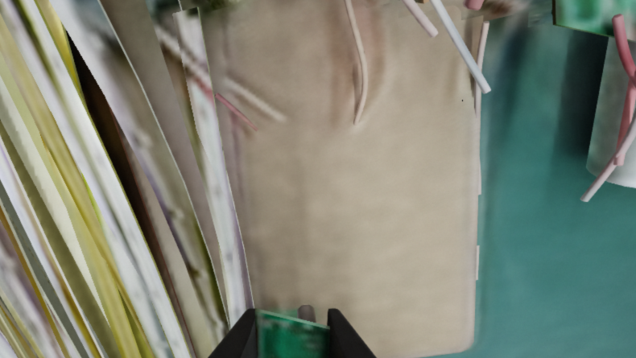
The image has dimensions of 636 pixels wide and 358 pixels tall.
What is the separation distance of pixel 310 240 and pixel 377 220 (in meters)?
0.02

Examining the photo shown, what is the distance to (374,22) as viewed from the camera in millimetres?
96

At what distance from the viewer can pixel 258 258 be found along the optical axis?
0.12 m

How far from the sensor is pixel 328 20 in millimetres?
95

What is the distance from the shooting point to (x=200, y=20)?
0.09 meters

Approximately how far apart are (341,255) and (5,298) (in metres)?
0.12

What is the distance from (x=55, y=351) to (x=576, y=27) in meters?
0.18

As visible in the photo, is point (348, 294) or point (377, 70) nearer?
point (377, 70)

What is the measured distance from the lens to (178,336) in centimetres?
12.4

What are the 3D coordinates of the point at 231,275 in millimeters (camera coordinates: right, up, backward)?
(-32, -35, -123)

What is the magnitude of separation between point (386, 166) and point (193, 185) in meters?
0.06

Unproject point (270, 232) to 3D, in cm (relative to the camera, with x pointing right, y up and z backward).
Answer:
(-1.7, -1.9, -12.0)

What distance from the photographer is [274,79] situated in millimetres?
100

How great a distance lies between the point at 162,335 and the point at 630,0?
0.16 meters

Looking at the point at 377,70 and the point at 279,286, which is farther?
the point at 279,286

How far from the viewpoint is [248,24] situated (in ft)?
0.31

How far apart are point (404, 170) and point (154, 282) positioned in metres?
0.09

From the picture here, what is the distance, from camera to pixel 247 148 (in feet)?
0.35

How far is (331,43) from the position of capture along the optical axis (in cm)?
9.7

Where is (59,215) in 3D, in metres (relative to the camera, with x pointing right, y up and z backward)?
(-0.088, -0.012, -0.112)

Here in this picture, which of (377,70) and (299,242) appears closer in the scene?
(377,70)
